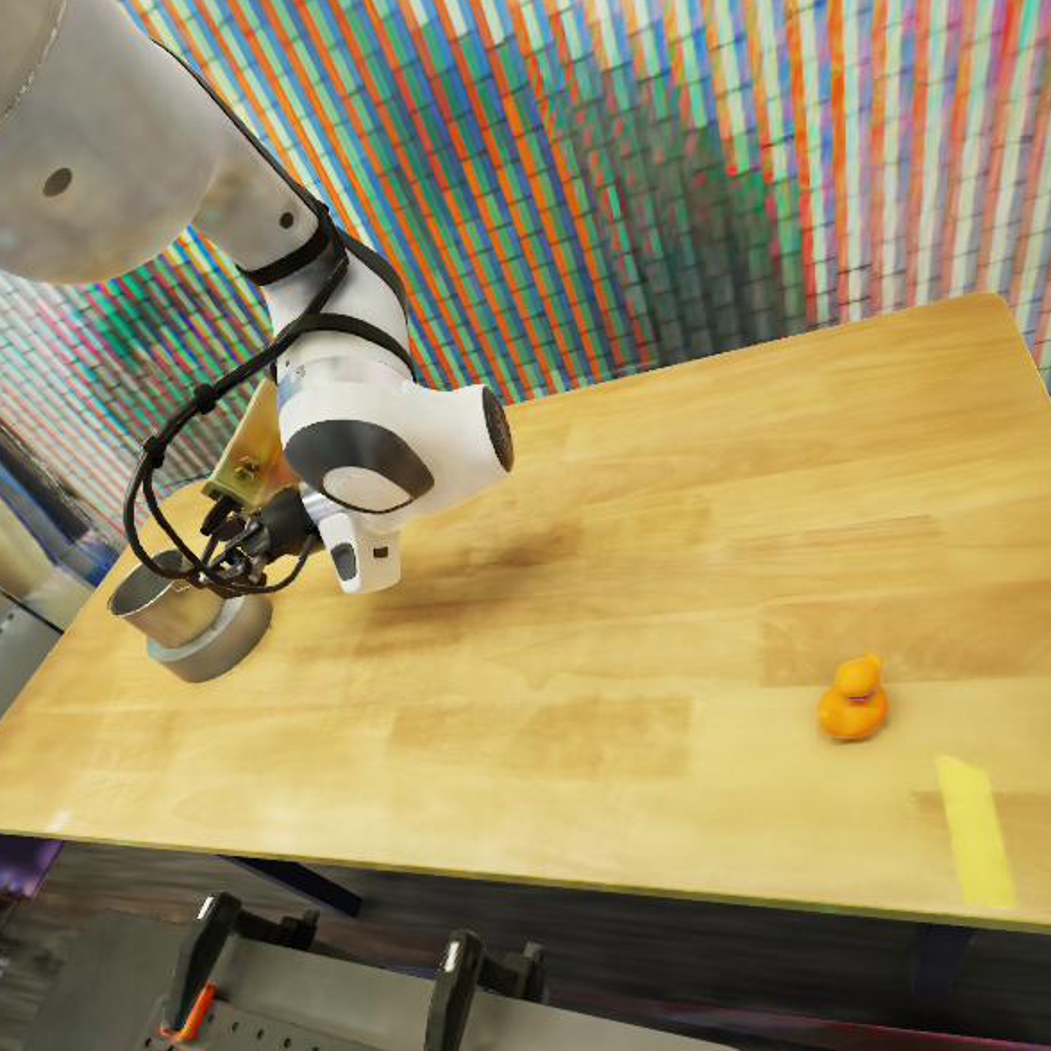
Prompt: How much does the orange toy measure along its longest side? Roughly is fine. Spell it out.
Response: six centimetres

